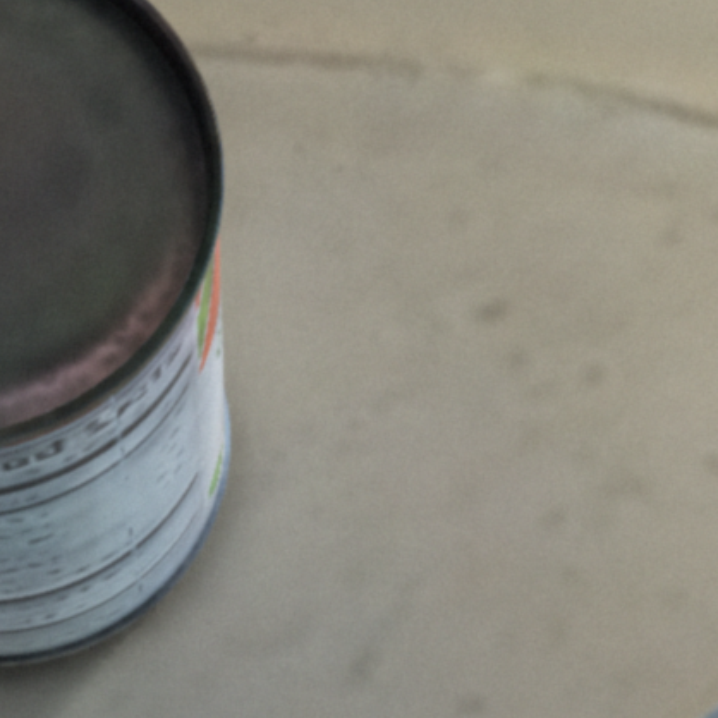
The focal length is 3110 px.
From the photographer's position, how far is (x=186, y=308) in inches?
15.76

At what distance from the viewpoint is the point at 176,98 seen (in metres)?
0.414

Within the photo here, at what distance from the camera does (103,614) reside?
0.490 m

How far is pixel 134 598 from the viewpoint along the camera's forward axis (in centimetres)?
49.4

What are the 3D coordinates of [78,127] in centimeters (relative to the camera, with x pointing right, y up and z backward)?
(-3.7, 3.1, -41.2)

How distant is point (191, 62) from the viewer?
1.349 ft

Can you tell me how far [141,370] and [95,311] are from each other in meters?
0.010

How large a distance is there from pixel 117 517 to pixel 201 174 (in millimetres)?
63

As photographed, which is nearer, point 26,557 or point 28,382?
point 28,382

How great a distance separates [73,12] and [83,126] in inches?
0.66

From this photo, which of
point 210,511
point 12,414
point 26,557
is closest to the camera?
point 12,414

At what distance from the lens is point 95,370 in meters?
0.401

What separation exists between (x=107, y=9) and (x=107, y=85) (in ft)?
0.037

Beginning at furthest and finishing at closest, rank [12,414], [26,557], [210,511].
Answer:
[210,511]
[26,557]
[12,414]

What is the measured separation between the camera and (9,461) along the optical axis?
0.405 metres

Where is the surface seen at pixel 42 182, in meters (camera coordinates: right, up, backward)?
(-0.042, 0.023, -0.409)

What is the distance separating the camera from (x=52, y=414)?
39.4 centimetres

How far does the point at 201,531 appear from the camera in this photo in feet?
1.654

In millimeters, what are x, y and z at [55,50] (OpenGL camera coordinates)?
(-40, 41, -416)

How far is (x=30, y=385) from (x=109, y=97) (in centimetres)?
4.2

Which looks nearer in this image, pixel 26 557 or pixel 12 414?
pixel 12 414
